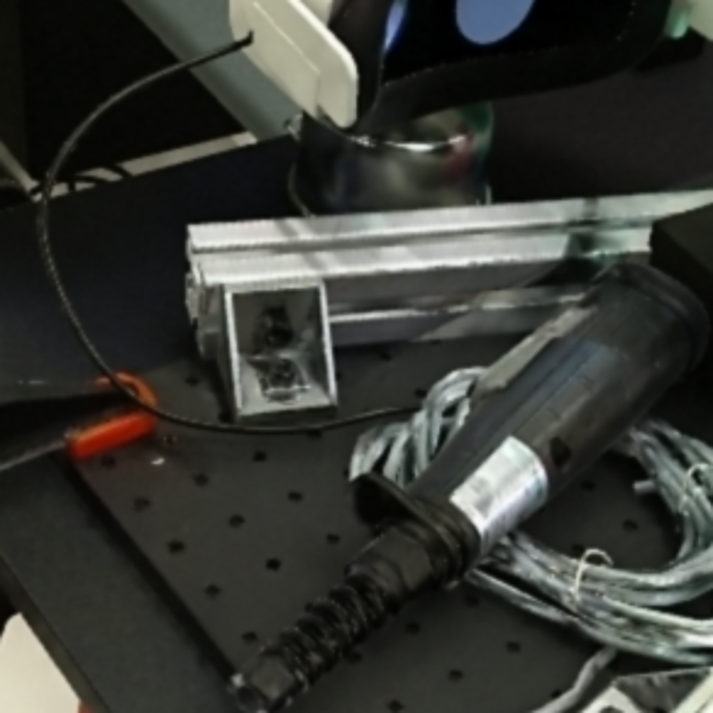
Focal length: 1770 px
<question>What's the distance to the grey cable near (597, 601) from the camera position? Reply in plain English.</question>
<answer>Somewhere near 59.8 cm.</answer>
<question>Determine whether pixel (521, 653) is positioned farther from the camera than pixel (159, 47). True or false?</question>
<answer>false</answer>
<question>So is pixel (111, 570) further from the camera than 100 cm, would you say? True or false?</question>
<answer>false</answer>
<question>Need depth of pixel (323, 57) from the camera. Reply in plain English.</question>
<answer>67.0 cm.</answer>
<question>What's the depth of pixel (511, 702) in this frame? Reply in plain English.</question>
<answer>59.1 cm.</answer>
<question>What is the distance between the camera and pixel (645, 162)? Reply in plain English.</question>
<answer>Its depth is about 87.8 cm.</answer>
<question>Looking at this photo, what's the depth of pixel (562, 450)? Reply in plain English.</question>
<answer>62.8 cm from the camera.</answer>
